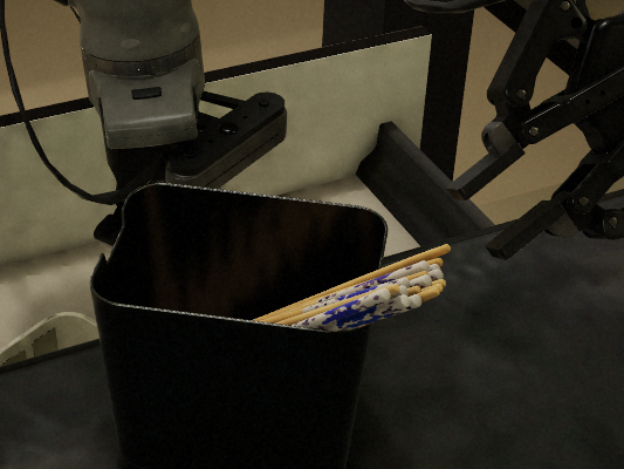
(1) Estimate depth: the spot at pixel (x=385, y=170).
(A) 130cm
(B) 565cm
(C) 271cm
(D) 62cm
Solution: A
(2) Does the gap between the lens and the spot at pixel (x=436, y=454) exceed 100cm?
(A) Yes
(B) No
Solution: B
(3) Would you say the spot at pixel (x=468, y=448) sits under 160cm away from the camera?
(A) No
(B) Yes
Solution: B
(4) Estimate the real-world distance between the spot at pixel (x=129, y=379) and the spot at pixel (x=385, y=170).
(A) 106cm
(B) 177cm
(C) 38cm
(D) 64cm
Solution: D
(5) Quick one: depth of the spot at pixel (x=129, y=379)?
(A) 149cm
(B) 70cm
(C) 33cm
Solution: B
(6) is the spot at pixel (x=131, y=43) behind the spot at pixel (x=274, y=375) depth-wise
(A) Yes
(B) No
Solution: A
(7) The spot at pixel (x=468, y=448) to the spot at pixel (x=358, y=358), how far?
(A) 13cm
(B) 7cm
(C) 25cm
Solution: A
(8) How far is the spot at pixel (x=358, y=358) from where the picture was taken?
(A) 26cm
(B) 16cm
(C) 67cm
(D) 42cm
Solution: C
